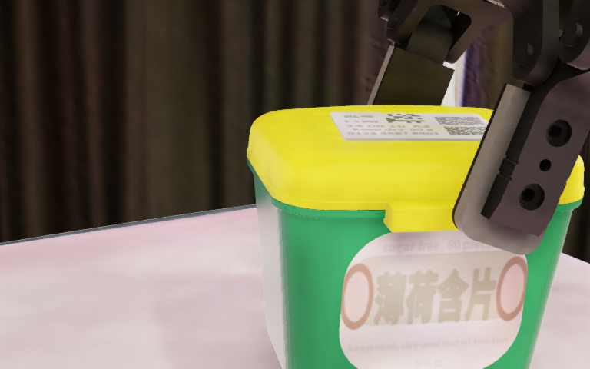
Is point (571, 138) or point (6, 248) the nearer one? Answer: point (571, 138)
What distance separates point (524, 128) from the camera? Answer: 0.222m
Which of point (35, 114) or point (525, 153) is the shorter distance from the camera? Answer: point (525, 153)
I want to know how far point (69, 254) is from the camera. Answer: 0.359m
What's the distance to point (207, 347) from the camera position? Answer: 0.306m
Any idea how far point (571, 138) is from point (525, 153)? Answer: 0.012m
